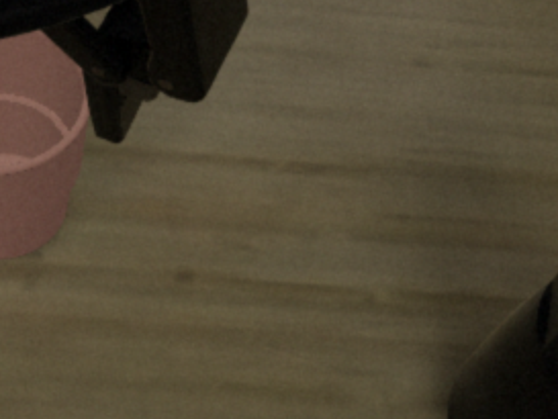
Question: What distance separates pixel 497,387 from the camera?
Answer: It's roughly 0.338 m from the lens.

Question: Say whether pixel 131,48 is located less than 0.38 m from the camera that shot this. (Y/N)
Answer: Y

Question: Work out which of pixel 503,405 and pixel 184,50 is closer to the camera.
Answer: The nearer one is pixel 184,50.

